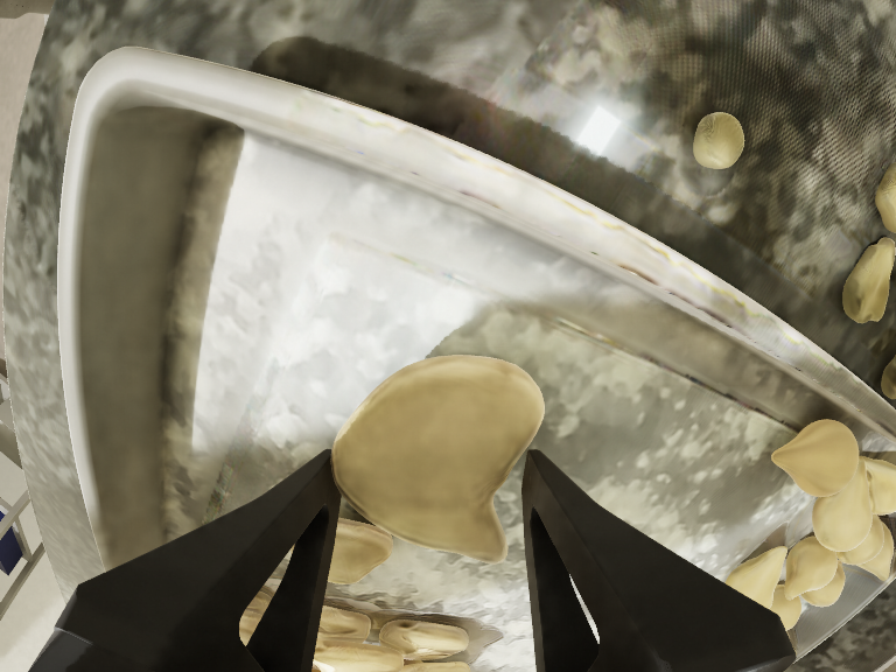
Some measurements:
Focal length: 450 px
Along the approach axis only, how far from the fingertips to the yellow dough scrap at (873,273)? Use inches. 0.7 in
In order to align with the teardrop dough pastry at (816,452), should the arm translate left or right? right
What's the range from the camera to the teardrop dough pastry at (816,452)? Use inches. 4.7 in
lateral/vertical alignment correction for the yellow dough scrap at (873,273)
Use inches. 5.7 in to the right; 2.2 in up
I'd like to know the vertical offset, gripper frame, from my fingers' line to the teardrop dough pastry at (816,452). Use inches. 0.4 in down
